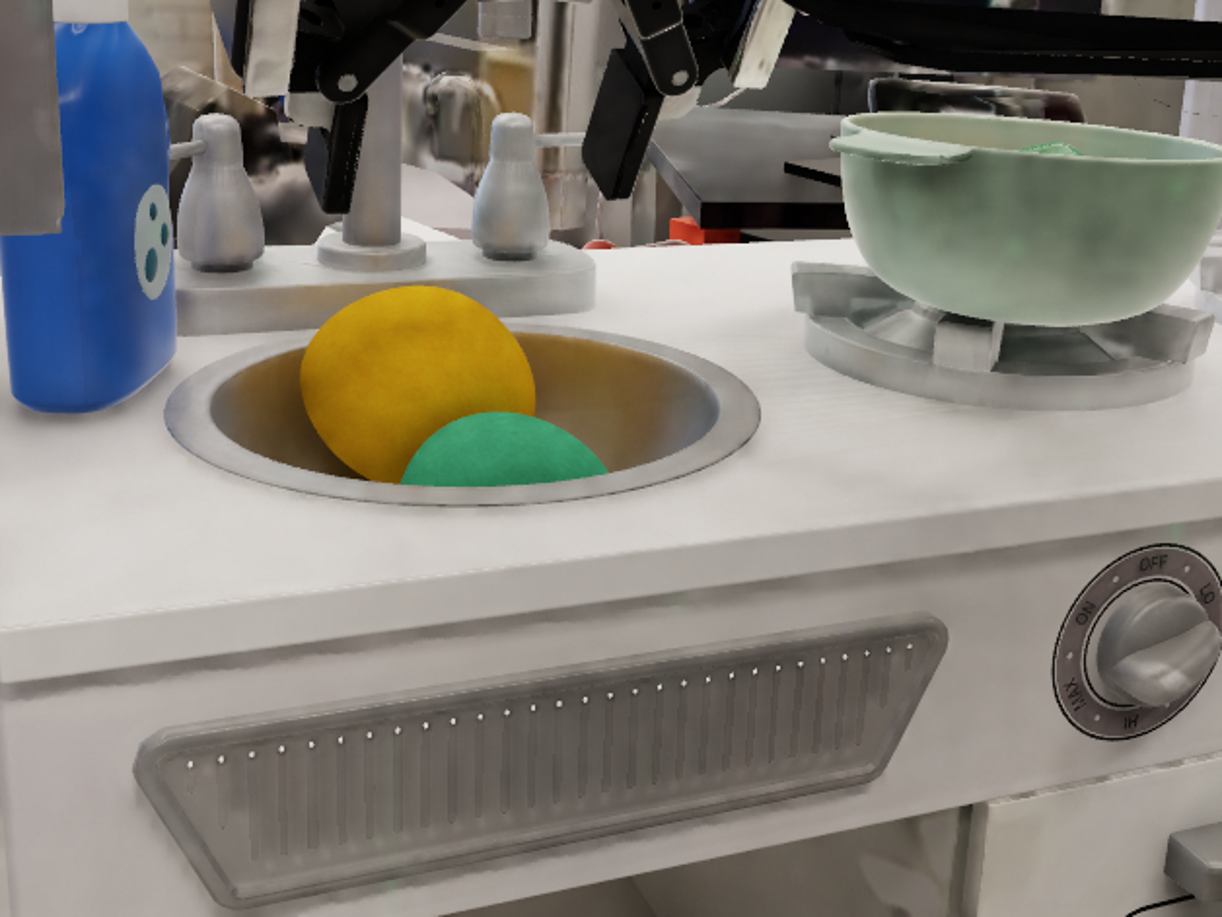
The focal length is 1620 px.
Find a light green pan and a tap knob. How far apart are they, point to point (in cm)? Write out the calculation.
Light green pan: pixel (948, 217), depth: about 44.5 cm
Tap knob: pixel (211, 230), depth: about 51.9 cm
Gap across the image: about 22.8 cm
Depth gap = 51.9 - 44.5 = 7.4 cm
Total distance = sqrt(gap across the image^2 + depth gap^2) = sqrt(22.8^2 + 7.4^2) = 24.0 cm
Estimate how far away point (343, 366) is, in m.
0.463
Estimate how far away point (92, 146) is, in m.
0.412
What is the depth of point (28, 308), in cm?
42.0
